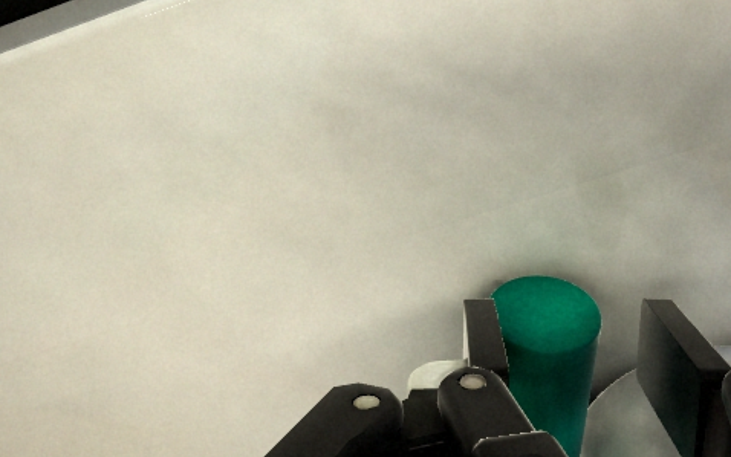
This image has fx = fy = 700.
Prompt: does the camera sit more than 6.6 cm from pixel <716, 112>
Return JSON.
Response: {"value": true}

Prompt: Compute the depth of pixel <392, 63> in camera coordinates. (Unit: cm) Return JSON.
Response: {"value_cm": 15.1}

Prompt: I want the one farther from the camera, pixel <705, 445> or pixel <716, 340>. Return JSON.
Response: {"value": "pixel <716, 340>"}

